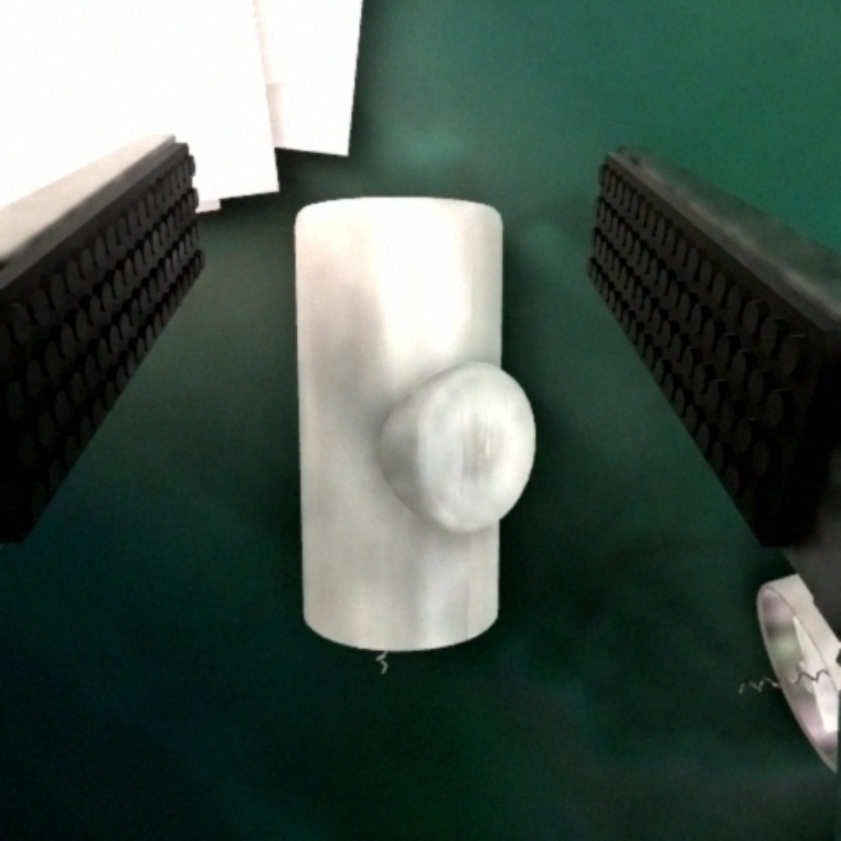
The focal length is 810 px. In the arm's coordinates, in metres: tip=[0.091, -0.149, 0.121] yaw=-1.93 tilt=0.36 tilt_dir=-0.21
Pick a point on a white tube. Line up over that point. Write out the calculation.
White tube: at (409, 278)
Spot straight below the gripper: (403, 222)
Offset right in the image ~ 0.001 m
Offset up in the image ~ -0.011 m
Image right, in the arm's axes = (cos(yaw), sin(yaw)) = (cos(-1.93), sin(-1.93)) = (-0.352, -0.936)
Image up, in the arm's axes = (-sin(yaw), cos(yaw)) = (0.936, -0.352)
Move = offset right * image right + offset up * image up = 0.001 * (-0.352, -0.936) + (-0.011) * (0.936, -0.352) = (-0.011, 0.003) m
Goal = tip + move = (0.091, -0.149) + (-0.011, 0.003) = (0.080, -0.146) m
Distance to move = sqrt((-0.011)**2 + 0.003**2) = 0.011 m
Lined up to begin with (within 0.02 m)? 0.011 < 0.02, so yes
